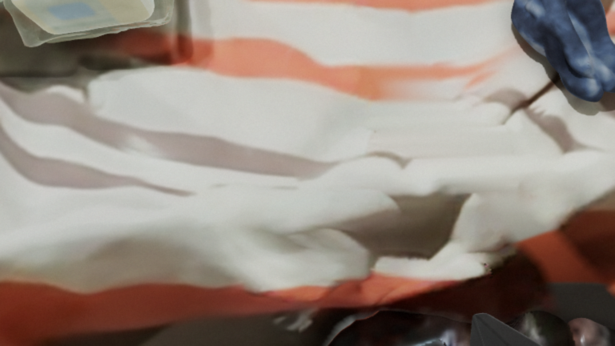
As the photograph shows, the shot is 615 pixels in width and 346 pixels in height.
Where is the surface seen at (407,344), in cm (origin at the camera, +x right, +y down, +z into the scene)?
(5.7, 9.7, 28.0)

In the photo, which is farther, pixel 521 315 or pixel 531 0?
pixel 521 315

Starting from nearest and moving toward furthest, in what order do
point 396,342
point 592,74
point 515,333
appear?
point 515,333 → point 592,74 → point 396,342

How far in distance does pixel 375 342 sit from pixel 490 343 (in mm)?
194

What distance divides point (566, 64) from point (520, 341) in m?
0.202

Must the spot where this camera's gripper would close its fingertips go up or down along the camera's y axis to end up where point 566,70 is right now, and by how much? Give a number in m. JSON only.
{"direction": "up", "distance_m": 0.092}

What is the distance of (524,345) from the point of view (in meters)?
0.087

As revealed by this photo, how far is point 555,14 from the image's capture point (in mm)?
239

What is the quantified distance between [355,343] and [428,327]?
44mm

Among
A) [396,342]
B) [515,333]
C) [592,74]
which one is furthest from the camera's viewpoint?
[396,342]

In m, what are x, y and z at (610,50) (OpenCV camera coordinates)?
(0.149, -0.061, 0.243)

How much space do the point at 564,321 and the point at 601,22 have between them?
0.563 feet

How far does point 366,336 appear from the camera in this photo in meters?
0.283

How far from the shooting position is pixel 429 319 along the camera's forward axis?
295mm

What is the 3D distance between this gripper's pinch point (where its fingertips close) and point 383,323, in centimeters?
19.2

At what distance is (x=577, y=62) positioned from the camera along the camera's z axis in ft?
0.788

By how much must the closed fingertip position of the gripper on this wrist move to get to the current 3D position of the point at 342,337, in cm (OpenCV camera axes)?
(1.8, 5.5, 17.7)

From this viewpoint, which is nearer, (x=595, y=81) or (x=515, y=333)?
(x=515, y=333)

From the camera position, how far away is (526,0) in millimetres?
253

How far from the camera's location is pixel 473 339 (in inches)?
4.20

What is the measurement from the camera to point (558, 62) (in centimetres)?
24.9

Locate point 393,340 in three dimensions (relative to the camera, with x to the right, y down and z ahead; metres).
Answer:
(0.049, 0.096, 0.282)

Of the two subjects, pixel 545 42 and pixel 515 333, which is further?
pixel 545 42

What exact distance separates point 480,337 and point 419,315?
0.673ft

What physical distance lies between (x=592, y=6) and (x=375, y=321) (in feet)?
0.665

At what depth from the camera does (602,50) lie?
245mm
